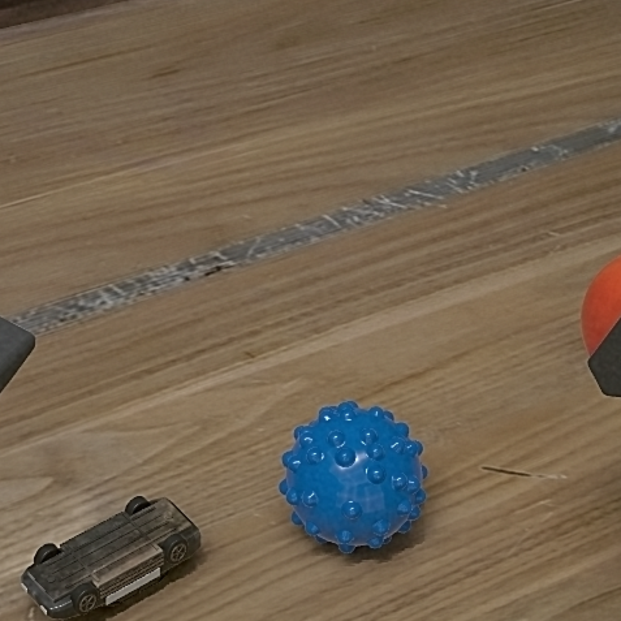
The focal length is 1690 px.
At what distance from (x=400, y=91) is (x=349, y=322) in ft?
0.713

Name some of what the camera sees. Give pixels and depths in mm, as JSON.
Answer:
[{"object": "black toy car", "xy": [99, 570], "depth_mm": 669}, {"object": "blue spiky ball", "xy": [371, 475], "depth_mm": 679}]

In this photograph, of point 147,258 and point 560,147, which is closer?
point 147,258

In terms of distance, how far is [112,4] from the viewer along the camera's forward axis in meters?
1.061

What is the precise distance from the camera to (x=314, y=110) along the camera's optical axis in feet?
3.211

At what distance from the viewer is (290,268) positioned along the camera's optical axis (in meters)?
0.863

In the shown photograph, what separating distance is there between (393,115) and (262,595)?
14.67 inches

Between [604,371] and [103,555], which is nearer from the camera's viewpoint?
[604,371]

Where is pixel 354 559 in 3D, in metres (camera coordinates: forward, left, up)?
(0.711, -0.019, -0.105)

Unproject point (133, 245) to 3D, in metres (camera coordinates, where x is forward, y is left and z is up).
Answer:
(0.872, 0.091, 0.033)

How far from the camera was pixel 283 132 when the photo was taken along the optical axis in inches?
37.77

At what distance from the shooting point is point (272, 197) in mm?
910

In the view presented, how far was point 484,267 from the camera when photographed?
0.871 meters

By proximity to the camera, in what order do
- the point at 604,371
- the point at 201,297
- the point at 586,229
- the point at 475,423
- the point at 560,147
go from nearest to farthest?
the point at 604,371, the point at 475,423, the point at 201,297, the point at 586,229, the point at 560,147

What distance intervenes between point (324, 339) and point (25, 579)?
0.705 feet

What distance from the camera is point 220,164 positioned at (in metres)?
0.932

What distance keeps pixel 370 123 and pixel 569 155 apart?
0.116m

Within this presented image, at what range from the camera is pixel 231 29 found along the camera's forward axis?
3.428 ft
